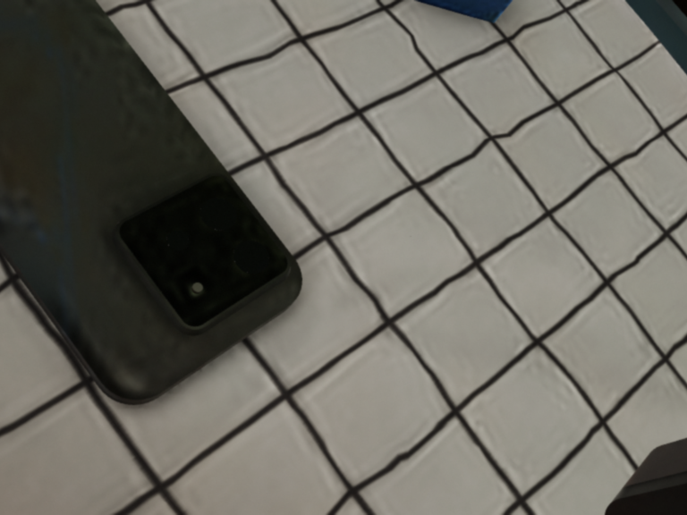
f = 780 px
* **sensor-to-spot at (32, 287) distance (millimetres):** 231
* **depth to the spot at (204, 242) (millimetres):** 252
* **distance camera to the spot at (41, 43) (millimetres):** 264
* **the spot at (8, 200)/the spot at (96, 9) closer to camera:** spot at (8, 200)
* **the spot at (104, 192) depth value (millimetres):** 251
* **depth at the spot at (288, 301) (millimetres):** 258
